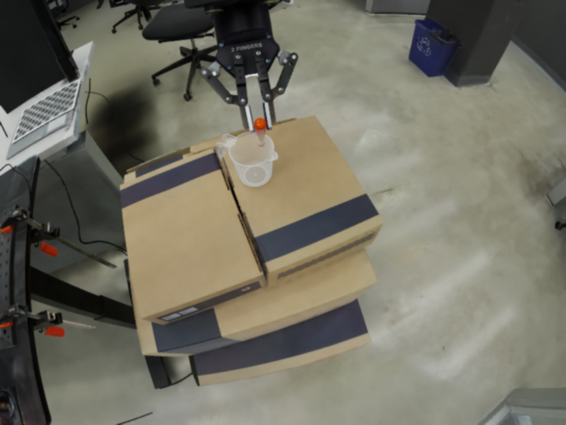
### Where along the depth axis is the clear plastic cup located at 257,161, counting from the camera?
23 inches or so.

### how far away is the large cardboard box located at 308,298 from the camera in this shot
Roughly 22 inches.

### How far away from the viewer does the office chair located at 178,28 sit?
It's about 52 inches away.

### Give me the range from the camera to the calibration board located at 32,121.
26 inches, roughly.

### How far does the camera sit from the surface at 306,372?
I'd estimate 39 inches.

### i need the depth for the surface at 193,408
It's about 36 inches away.

